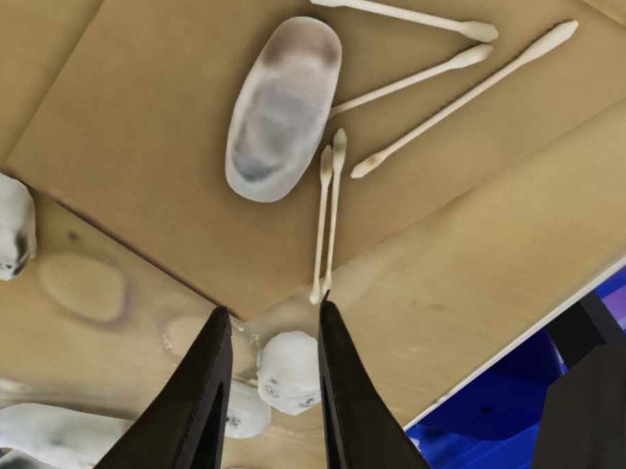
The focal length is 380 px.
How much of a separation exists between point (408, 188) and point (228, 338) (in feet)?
0.289

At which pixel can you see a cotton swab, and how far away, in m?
(339,160), 0.136 m

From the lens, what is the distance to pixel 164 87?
12.6 centimetres

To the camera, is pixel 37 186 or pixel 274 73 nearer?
pixel 274 73

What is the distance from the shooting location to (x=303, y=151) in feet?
0.407

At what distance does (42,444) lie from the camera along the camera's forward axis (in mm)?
277

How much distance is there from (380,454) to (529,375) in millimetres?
790

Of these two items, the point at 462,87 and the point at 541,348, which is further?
the point at 541,348

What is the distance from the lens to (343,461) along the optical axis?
6.6cm

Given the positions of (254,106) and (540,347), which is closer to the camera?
(254,106)

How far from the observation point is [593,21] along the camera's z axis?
0.360 ft

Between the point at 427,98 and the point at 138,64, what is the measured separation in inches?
3.79

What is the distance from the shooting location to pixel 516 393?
2.400 feet

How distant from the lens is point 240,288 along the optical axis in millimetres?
189

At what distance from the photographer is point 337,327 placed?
96 mm

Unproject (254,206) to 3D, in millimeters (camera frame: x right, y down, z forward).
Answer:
(-25, -12, 156)

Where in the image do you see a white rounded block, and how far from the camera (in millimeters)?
(281, 361), 212 millimeters

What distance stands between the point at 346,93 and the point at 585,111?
7.8 centimetres

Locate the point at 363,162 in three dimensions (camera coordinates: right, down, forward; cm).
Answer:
(1.8, -2.6, 13.8)
